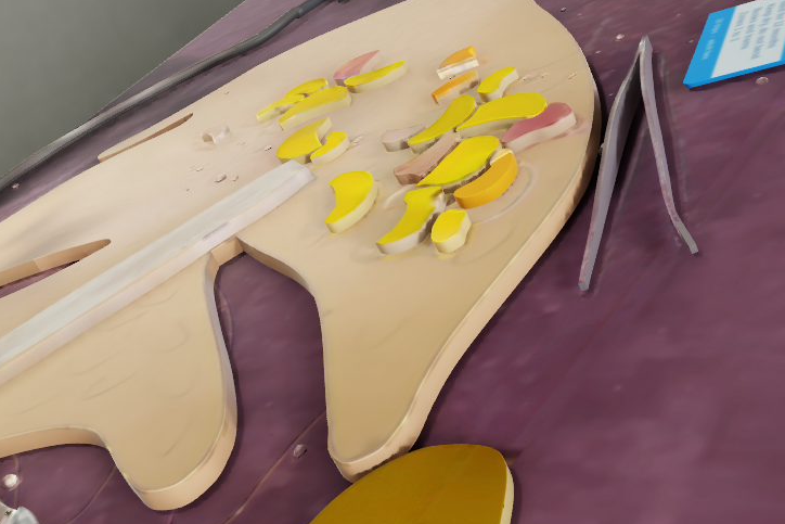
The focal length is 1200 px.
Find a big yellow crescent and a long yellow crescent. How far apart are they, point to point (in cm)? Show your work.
Big yellow crescent: pixel (351, 204), depth ≈ 34.2 cm
Long yellow crescent: pixel (528, 105), depth ≈ 34.4 cm
Difference in the image plane ≈ 5.8 cm
Depth difference = 34.4 − 34.2 = 0.2 cm
Straight-line distance = √(difference in the image plane² + depth difference²) = √(5.8² + 0.2²) = 5.8 cm
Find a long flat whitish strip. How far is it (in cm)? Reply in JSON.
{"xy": [202, 235], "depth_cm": 37.4}
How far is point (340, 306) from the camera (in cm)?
29.7
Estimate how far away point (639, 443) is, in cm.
21.2
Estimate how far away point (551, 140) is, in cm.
32.6
